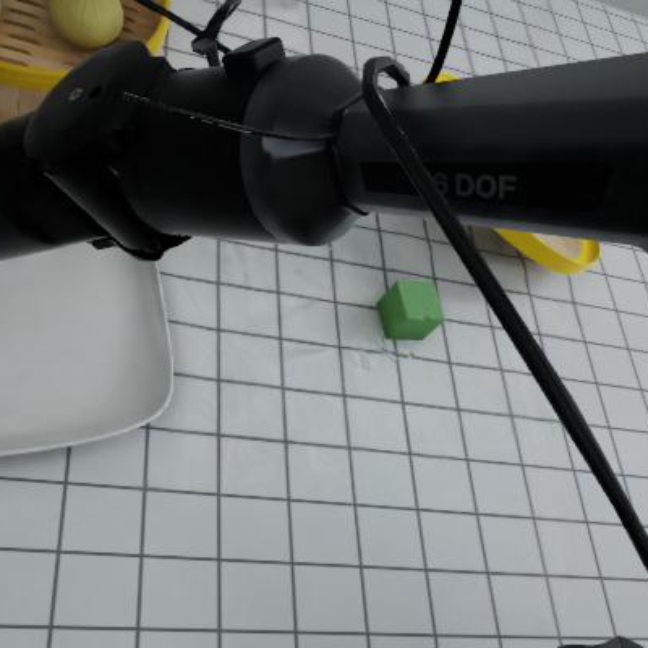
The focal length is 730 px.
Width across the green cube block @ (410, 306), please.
4.5 centimeters

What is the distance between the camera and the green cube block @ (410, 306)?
54.2 centimeters

